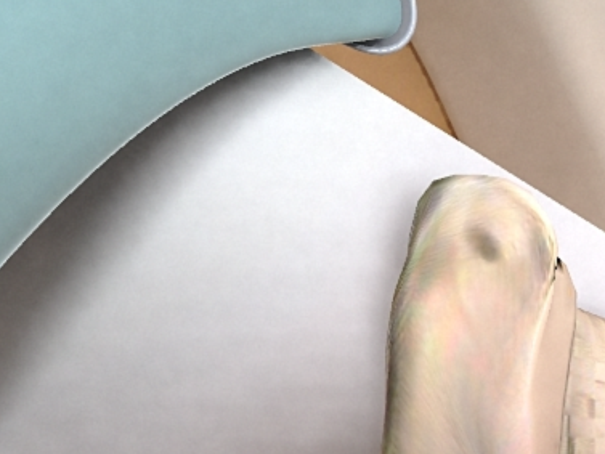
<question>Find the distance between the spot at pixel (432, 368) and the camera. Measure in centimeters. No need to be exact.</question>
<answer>9</answer>
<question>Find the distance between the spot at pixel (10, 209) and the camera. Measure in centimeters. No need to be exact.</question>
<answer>13</answer>
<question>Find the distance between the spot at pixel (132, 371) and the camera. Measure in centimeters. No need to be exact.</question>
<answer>17</answer>
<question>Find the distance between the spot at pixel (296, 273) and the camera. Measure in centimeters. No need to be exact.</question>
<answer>17</answer>
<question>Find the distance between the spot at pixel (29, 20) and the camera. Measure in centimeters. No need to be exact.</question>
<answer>12</answer>
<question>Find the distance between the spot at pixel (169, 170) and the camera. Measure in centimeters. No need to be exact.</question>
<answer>18</answer>
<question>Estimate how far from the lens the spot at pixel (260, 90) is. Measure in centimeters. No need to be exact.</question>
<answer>18</answer>
